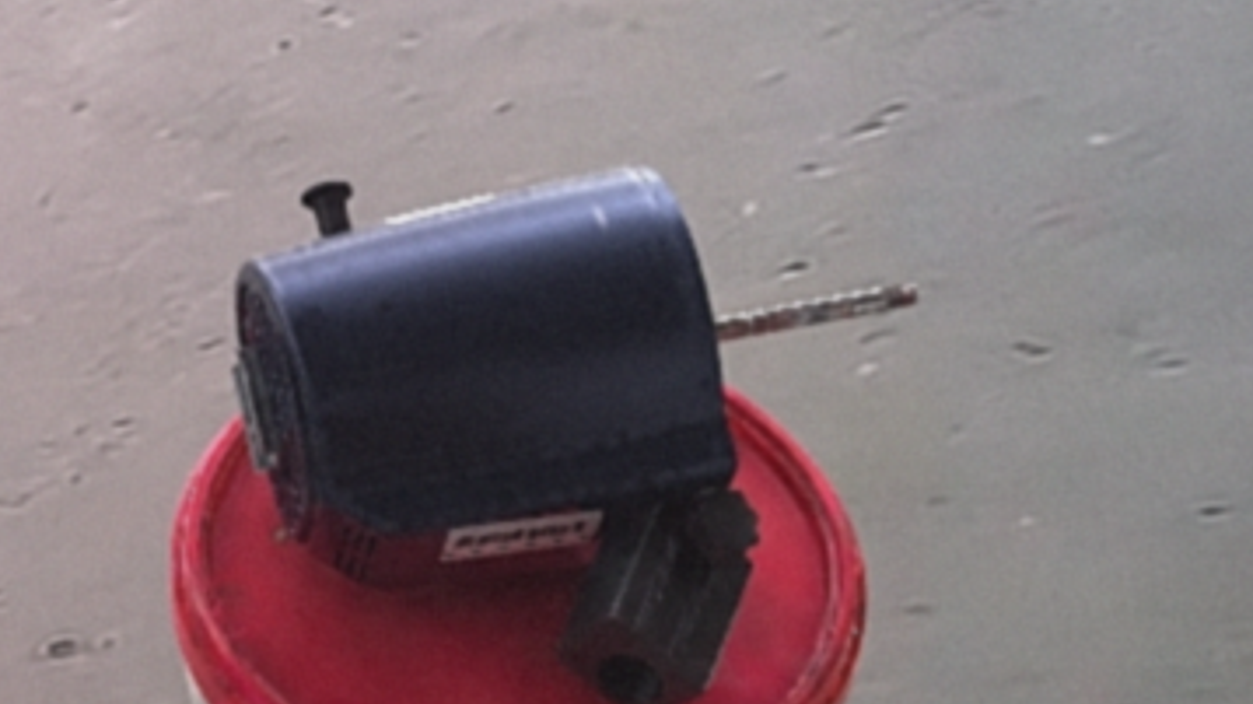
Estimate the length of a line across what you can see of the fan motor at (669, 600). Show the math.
Real size ~ 4.8 cm
Endpoints: (591, 567), (731, 626)
Apparent size = sqrt((731 - 591)**2 + (626 - 567)**2) = 152 px
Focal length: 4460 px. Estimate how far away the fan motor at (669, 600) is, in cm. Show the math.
Distance = focal length * real size / apparent size = 4460 * 4.8 / 152 = 140.8 cm
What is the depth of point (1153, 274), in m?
1.942
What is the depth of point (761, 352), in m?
1.898
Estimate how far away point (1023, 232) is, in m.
1.959
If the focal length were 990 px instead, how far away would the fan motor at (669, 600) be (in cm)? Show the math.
Distance = focal length * real size / apparent size = 990 * 4.8 / 152 = 31.3 cm
